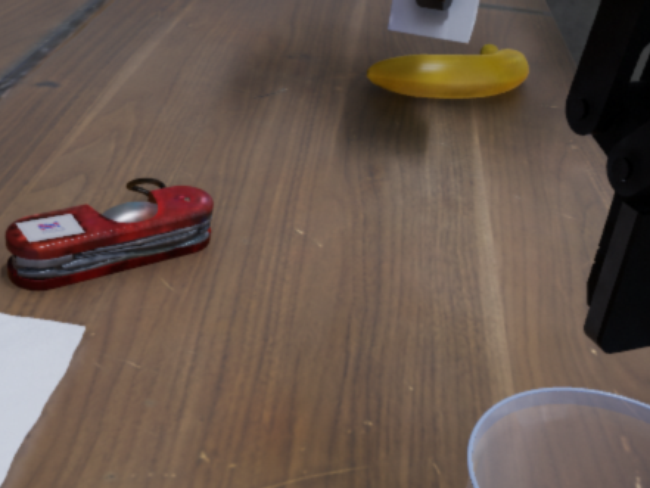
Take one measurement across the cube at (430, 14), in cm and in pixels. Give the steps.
Actual size ≈ 5.2 cm
Opposite edges: (390, 8), (474, 22)
Apparent size = √((474 − 390)² + (22 − 8)²) = 85 px
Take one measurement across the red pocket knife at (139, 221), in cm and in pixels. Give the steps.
Actual size ≈ 11.0 cm
Opposite edges: (11, 255), (213, 203)
Apparent size = √((213 − 11)² + (255 − 203)²) = 209 px
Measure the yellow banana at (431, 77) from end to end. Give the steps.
Actual size ≈ 13.8 cm
Opposite edges: (375, 85), (528, 64)
Apparent size = √((528 − 375)² + (85 − 64)²) = 154 px
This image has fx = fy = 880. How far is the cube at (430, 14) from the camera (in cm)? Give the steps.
Distance from the camera = focal length × actual size ÷ apparent size = 880 × 5.2 ÷ 85 = 53.8 cm
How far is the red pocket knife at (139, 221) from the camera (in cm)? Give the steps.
Distance from the camera = focal length × actual size ÷ apparent size = 880 × 11.0 ÷ 209 = 46.3 cm
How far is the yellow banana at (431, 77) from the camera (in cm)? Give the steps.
Distance from the camera = focal length × actual size ÷ apparent size = 880 × 13.8 ÷ 154 = 78.9 cm
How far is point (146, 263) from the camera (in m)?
0.471
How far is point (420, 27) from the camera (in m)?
0.550
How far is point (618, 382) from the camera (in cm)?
42.4
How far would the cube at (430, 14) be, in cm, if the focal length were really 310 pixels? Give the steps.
Distance from the camera = focal length × actual size ÷ apparent size = 310 × 5.2 ÷ 85 = 19.0 cm
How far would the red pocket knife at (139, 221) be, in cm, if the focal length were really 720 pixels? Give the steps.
Distance from the camera = focal length × actual size ÷ apparent size = 720 × 11.0 ÷ 209 = 37.9 cm
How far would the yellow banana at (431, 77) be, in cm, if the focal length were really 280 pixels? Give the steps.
Distance from the camera = focal length × actual size ÷ apparent size = 280 × 13.8 ÷ 154 = 25.1 cm
